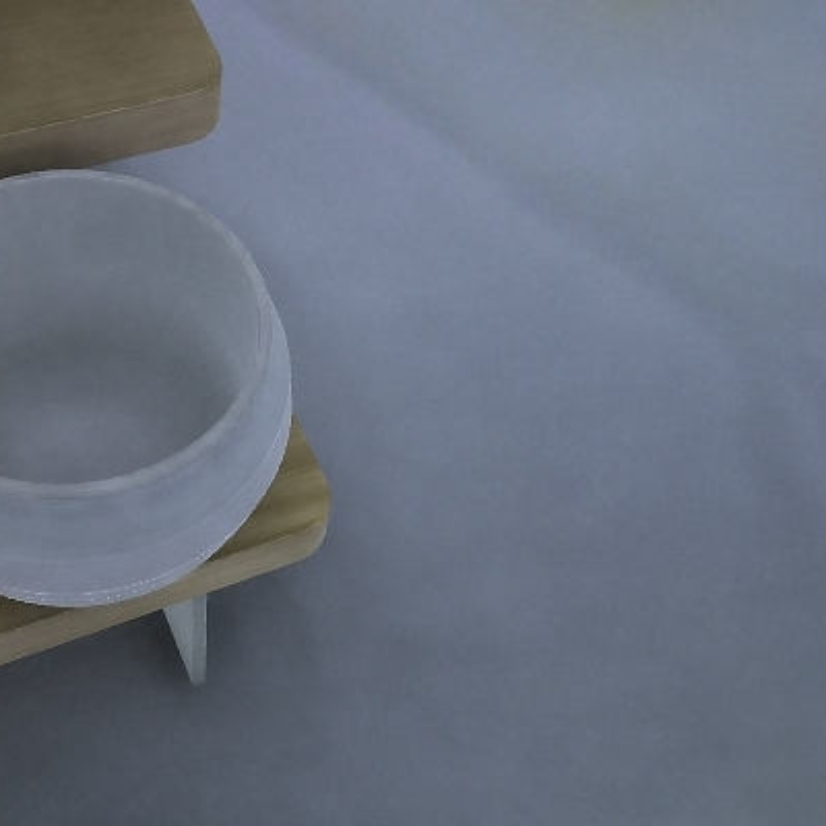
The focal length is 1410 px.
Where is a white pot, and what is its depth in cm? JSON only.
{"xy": [87, 461], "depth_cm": 22.0}
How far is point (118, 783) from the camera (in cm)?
25.1
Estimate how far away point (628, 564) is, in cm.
28.5
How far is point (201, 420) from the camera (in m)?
0.224
